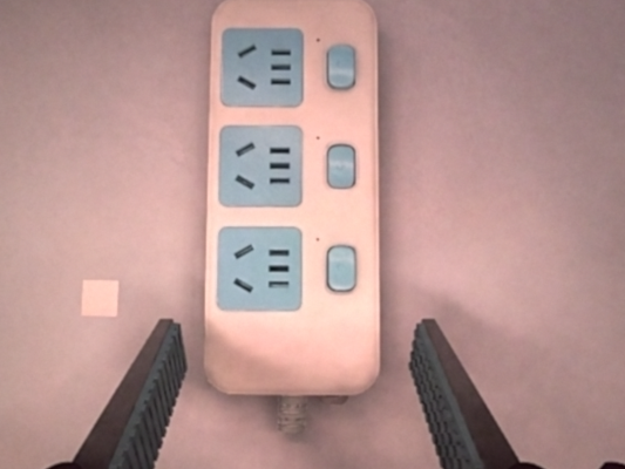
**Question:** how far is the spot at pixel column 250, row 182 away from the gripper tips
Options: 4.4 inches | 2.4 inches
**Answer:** 2.4 inches

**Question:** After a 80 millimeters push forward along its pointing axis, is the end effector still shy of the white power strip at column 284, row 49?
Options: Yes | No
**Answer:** No

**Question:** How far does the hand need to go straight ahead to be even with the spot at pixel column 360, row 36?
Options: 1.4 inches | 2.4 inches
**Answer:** 2.4 inches

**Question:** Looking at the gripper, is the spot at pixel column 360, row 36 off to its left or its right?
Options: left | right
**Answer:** right

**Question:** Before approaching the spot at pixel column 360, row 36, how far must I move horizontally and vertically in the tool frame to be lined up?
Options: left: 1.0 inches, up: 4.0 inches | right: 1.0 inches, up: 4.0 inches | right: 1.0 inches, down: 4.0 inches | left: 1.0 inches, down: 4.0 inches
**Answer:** right: 1.0 inches, up: 4.0 inches

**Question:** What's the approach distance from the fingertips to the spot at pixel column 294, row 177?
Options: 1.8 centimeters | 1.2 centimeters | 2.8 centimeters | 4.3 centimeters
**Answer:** 2.8 centimeters

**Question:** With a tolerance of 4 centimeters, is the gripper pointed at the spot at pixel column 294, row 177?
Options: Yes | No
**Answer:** No

